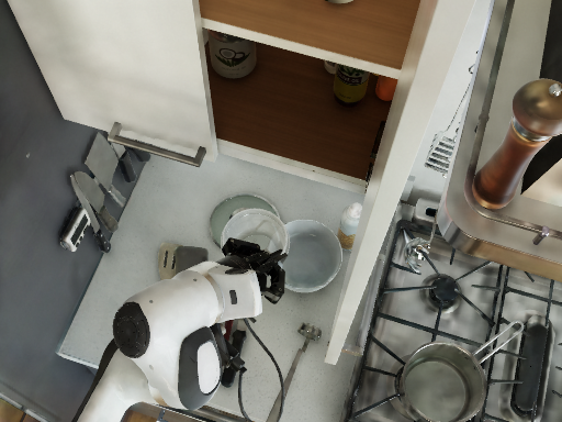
Q: Ranking the cleaver seen at 105,157 and the open cupboard door seen at 425,84 by distance from the camera, which comes out farther?
A: The cleaver
Q: Work out how far the steel saucepan seen at 454,388 is from the camera's viewpoint. (in centimeters)
A: 153.3 centimeters
Q: Give me the range from the camera to the wooden pepper mill seen at 517,143. (in centimeters)
A: 74.7 centimeters
Q: At what distance from the camera does the surface at 368,234 appear, in centimeters?
A: 64.4 centimeters
Q: Tell me the distance from the camera to the surface at 92,91. (in centimeters)
A: 116.0 centimeters
